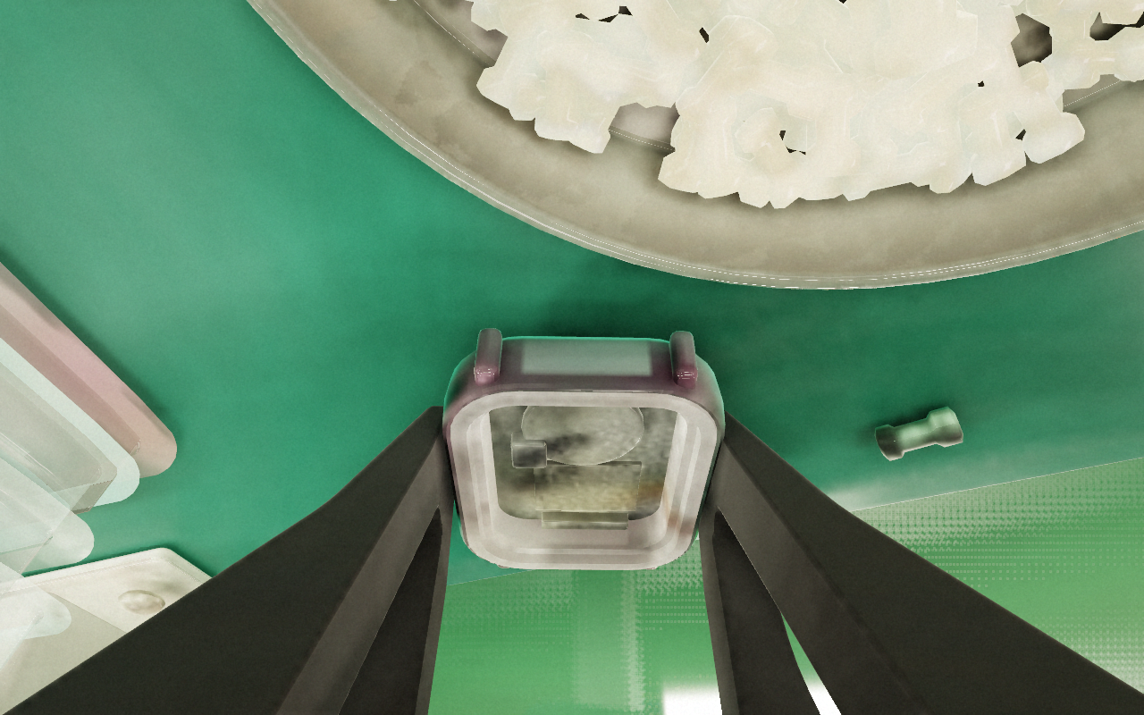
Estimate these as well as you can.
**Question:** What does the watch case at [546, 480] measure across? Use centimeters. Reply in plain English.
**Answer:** Measured across, the watch case at [546, 480] comes to 3.5 cm.

